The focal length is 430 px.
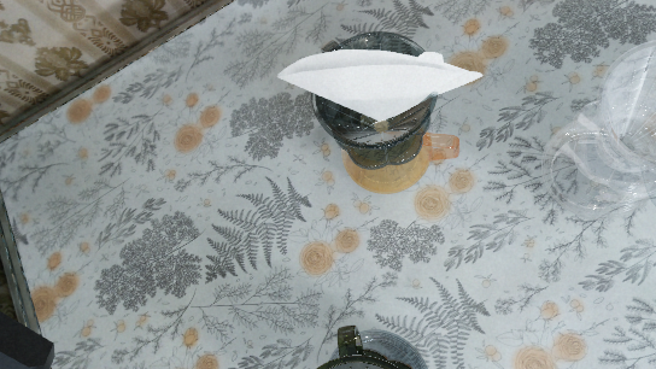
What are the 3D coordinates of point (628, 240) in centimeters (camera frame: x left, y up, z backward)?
(-31.1, -5.8, -43.7)

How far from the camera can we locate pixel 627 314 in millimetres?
421

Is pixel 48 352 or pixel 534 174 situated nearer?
pixel 48 352

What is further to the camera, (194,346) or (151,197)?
(151,197)

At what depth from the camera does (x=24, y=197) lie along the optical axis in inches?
23.73

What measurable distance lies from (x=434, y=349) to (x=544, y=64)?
34.8cm

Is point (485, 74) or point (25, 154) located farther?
point (25, 154)

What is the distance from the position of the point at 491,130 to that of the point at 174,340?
444 mm

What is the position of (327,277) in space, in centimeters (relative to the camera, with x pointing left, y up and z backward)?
(0.0, -10.7, -49.0)

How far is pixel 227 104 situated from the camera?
57.4cm

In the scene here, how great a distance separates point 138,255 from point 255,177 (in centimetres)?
17.7

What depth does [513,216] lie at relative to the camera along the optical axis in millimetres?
466

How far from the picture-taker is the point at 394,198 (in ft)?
1.631

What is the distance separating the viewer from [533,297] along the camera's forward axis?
1.450 feet

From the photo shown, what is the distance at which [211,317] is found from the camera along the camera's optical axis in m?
0.506

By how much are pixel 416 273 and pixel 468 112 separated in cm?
19.7

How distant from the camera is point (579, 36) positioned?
1.640 feet
